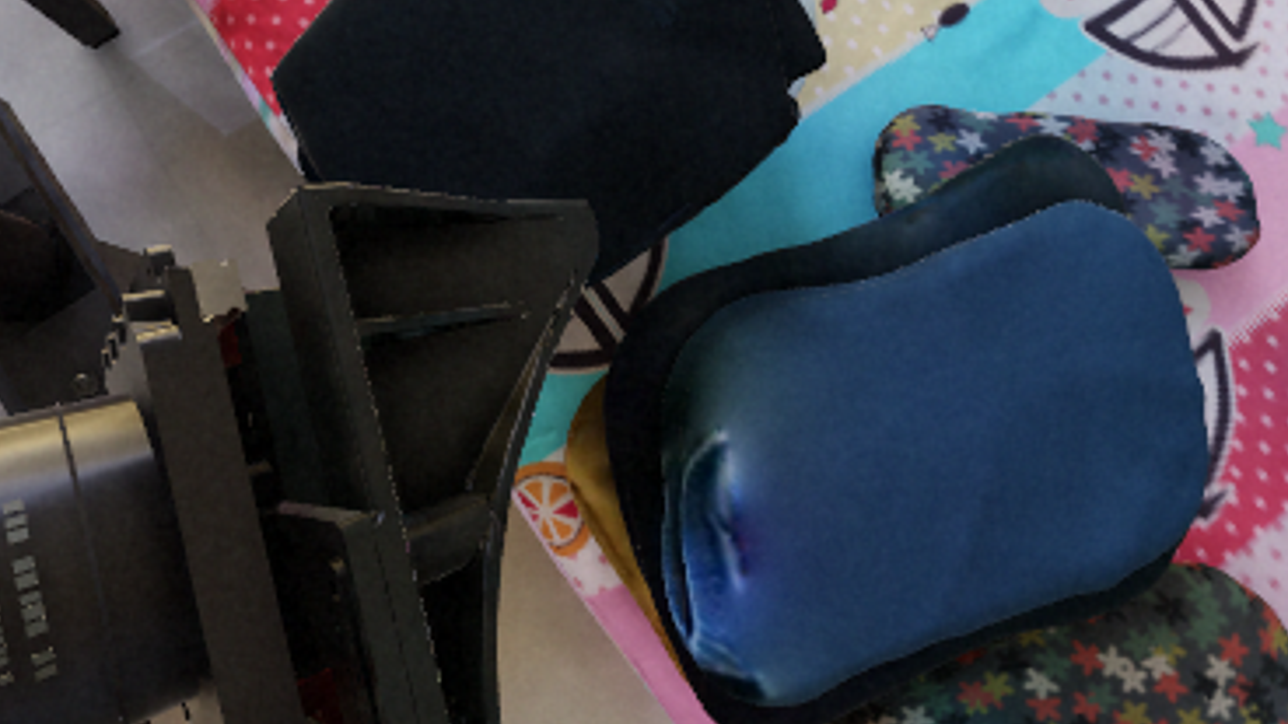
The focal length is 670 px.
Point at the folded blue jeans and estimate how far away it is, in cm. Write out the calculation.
Location: (817, 456)
Opposite edges: (662, 532), (1199, 374)
Span in pixels = √((1199 − 662)² + (532 − 374)²) = 560 px
True span ≈ 29.0 cm
Distance = focal length × true span / span in pixels = 670 × 29.0 / 560 = 34.7 cm
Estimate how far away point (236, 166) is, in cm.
97.5
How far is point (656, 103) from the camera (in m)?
0.29
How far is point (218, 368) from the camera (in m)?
0.10
